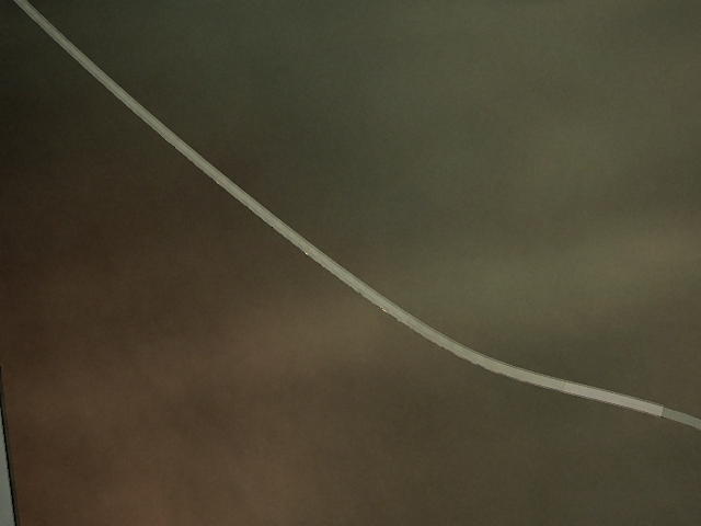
1. For this image, is the camera closer to point (231, 183) or not, when compared with point (677, 412)?
No.
2. Point (208, 164) to point (631, 406), how far in inches? Roughly is fine. Answer in a sentence.
Measured in 3D, the distance from point (208, 164) to point (631, 406) is 9 inches.
3. Which is at less depth: point (631, 406) or point (256, 209)? Answer in a sentence.
Of point (631, 406) and point (256, 209), the shallower in depth is point (631, 406).
4. How much farther from the camera is point (23, 4) than point (301, 243) in inches? Roughly is fine. Answer in a sentence.
Along the optical axis, point (23, 4) is offset behind point (301, 243) by 5 inches.
5. How far apart, point to point, are point (23, 4) and point (677, 412) in inches? Roughly is fine. Answer in a sentence.
A string stretched from point (23, 4) to point (677, 412) would measure 15 inches.
6. So how far away from us is point (208, 164) in this picture in inches? Roughly is fine. Answer in a sentence.
From the lens, point (208, 164) is about 30 inches away.
